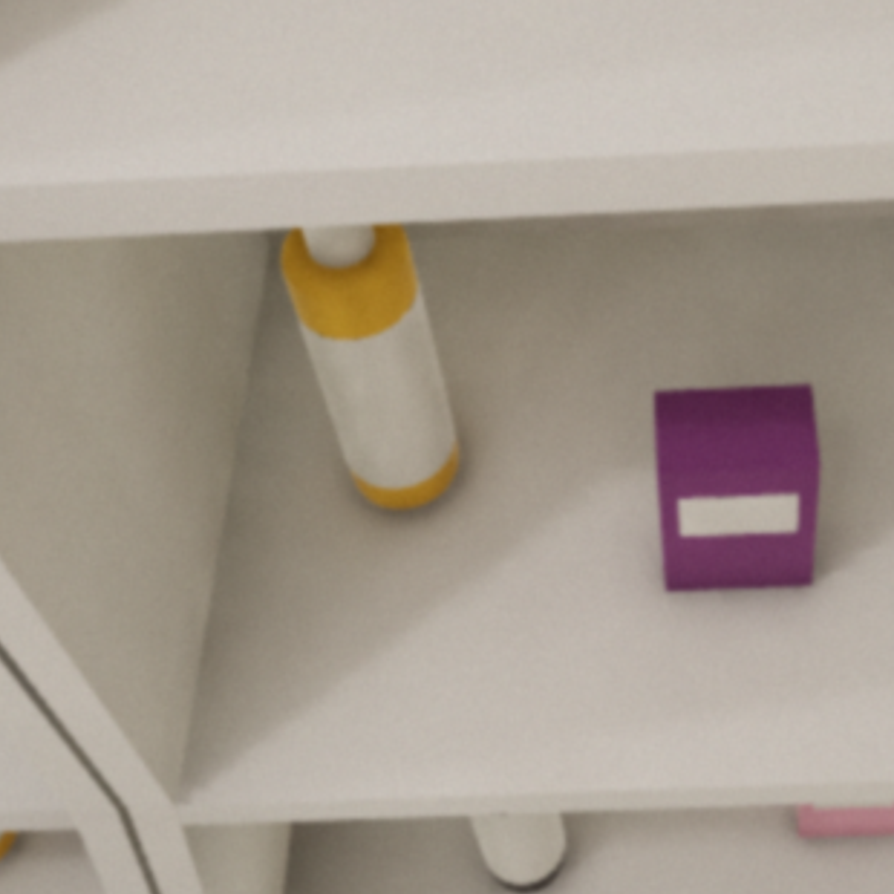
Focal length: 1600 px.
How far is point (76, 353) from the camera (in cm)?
56.4
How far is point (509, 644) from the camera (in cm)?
68.5
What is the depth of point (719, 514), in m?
0.647
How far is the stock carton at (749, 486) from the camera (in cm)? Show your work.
Actual span ≈ 6.3 cm
Opposite edges: (658, 491), (818, 484)
Apparent span = √((818 − 658)² + (491 − 484)²) = 160 px
Depth = focal length × actual span ÷ apparent span = 1600 × 6.3 ÷ 160 = 63.0 cm
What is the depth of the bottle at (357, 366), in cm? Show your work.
Actual span ≈ 5.0 cm
Opposite edges: (317, 377), (433, 346)
Apparent span = √((433 − 317)² + (377 − 346)²) = 120 px
Depth = focal length × actual span ÷ apparent span = 1600 × 5.0 ÷ 120 = 66.7 cm
